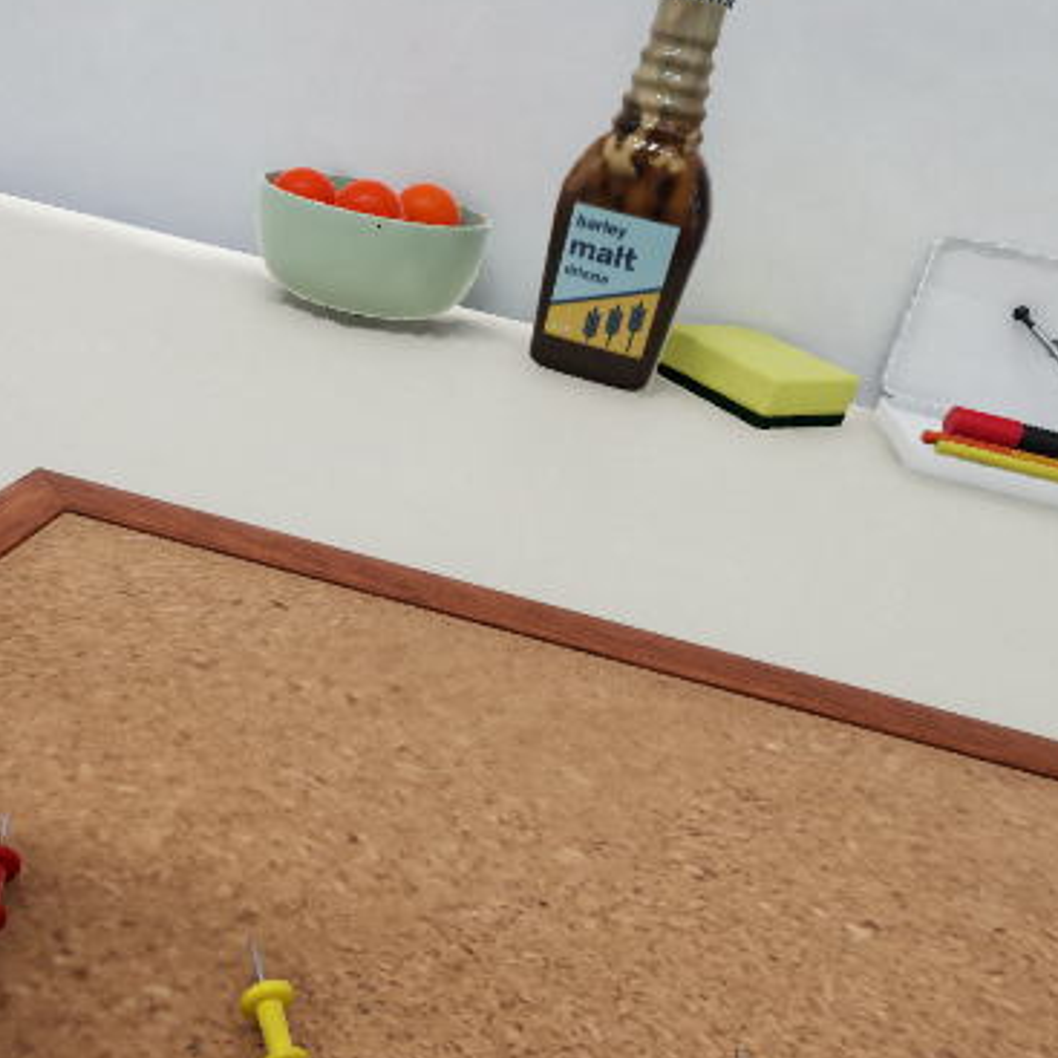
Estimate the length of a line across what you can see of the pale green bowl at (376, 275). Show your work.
Actual size ~ 11.9 cm
Opposite edges: (256, 232), (477, 272)
Size in the image = sqrt((477 - 256)**2 + (272 - 232)**2) = 225 px
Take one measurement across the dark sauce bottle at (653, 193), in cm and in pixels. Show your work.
Actual size ~ 7.2 cm
Opposite edges: (571, 170), (714, 211)
Size in the image = sqrt((714 - 571)**2 + (211 - 170)**2) = 149 px
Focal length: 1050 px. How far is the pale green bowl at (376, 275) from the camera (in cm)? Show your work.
Distance from the camera = focal length * actual size / size in the image = 1050 * 11.9 / 225 = 55.5 cm
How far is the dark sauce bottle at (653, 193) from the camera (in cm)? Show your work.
Distance from the camera = focal length * actual size / size in the image = 1050 * 7.2 / 149 = 50.7 cm
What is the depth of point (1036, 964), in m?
0.198
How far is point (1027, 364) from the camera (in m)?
0.589
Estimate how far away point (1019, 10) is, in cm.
52.0
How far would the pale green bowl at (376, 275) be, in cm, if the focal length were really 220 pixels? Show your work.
Distance from the camera = focal length * actual size / size in the image = 220 * 11.9 / 225 = 11.6 cm
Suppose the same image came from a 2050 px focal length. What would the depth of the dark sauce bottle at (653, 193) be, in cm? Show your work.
Distance from the camera = focal length * actual size / size in the image = 2050 * 7.2 / 149 = 99.1 cm
